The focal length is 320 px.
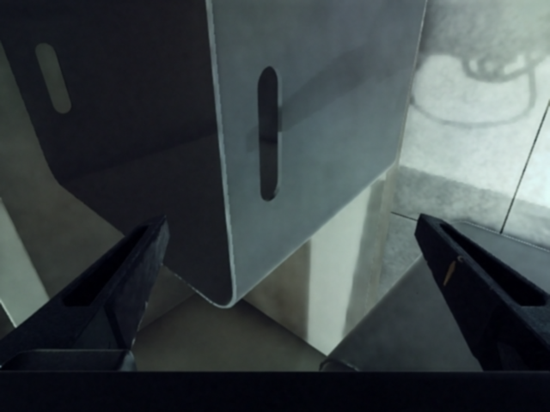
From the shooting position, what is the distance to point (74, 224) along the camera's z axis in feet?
1.879

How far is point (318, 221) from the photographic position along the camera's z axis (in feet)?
0.934

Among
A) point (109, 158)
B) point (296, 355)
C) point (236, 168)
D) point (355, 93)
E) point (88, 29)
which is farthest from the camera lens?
point (296, 355)

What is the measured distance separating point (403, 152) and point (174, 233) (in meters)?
0.325

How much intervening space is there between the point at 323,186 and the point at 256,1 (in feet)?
0.498

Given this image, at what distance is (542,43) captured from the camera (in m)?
0.317

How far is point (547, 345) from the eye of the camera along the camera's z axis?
0.066 m

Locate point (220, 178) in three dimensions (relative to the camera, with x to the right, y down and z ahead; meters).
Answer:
(-0.072, -0.036, 0.425)

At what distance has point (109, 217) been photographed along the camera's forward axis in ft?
1.158

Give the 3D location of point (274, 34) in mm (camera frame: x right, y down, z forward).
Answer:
(0, -90, 170)

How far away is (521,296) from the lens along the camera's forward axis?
0.088 m

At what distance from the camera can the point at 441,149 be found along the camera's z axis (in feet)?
1.368

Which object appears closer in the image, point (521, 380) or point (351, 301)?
point (521, 380)

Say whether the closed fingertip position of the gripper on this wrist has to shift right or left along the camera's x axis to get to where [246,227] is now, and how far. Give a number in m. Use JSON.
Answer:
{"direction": "left", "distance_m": 0.025}

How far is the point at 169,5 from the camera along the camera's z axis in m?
0.470

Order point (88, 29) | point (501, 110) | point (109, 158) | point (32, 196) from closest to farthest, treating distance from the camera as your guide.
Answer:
point (501, 110) < point (88, 29) < point (109, 158) < point (32, 196)

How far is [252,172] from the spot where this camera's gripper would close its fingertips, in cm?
7.3

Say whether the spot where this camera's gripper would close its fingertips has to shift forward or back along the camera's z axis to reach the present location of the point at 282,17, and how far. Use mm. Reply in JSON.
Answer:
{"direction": "forward", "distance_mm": 44}

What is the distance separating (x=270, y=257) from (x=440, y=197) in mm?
310

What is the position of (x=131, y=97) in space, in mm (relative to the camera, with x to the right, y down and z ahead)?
(-212, -161, 477)

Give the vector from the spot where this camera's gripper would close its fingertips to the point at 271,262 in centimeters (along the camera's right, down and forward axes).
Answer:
(-0.9, 3.4, 11.5)

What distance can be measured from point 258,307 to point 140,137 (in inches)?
19.43

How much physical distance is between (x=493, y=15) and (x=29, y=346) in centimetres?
44.6

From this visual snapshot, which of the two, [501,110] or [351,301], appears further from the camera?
[351,301]

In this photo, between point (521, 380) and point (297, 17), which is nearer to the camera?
point (521, 380)

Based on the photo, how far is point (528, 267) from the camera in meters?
0.345

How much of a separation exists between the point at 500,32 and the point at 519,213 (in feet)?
0.670
